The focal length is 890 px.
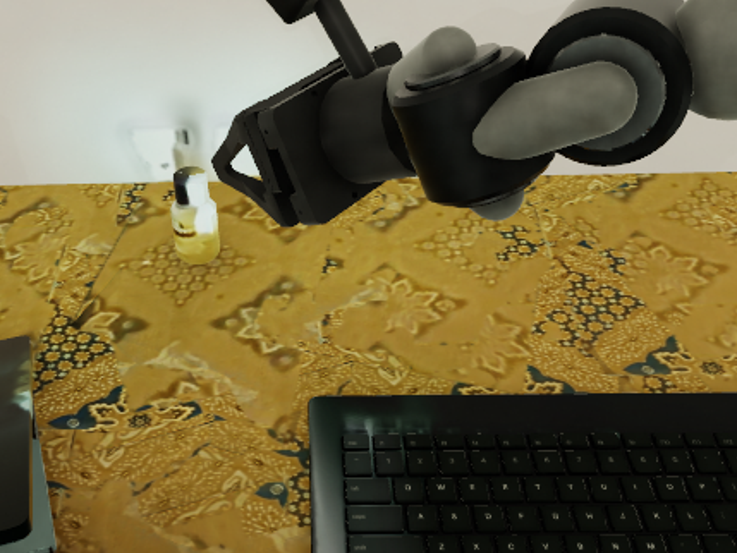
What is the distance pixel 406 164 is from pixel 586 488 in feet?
0.693

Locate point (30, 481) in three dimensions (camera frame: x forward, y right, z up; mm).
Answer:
(378, -149, -91)

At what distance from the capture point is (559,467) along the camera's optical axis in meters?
0.510

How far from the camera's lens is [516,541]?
0.473m

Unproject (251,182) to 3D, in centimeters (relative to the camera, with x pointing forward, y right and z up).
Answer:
(50.7, -6.8, 5.4)

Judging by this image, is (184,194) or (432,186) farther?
(184,194)

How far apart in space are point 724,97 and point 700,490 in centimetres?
24.7

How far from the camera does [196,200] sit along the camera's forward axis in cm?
60.6

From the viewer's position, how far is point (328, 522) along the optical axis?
1.561 feet

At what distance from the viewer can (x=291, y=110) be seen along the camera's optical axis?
1.452 ft

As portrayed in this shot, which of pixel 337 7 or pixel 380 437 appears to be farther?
pixel 380 437

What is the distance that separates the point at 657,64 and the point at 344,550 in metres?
0.280

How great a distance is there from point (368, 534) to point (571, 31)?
10.71 inches

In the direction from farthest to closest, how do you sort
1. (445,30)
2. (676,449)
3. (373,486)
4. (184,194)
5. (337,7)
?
(184,194)
(676,449)
(373,486)
(337,7)
(445,30)

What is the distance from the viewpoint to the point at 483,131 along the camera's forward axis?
357mm

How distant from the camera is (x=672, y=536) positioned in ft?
1.580

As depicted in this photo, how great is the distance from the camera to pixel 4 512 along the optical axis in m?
0.352
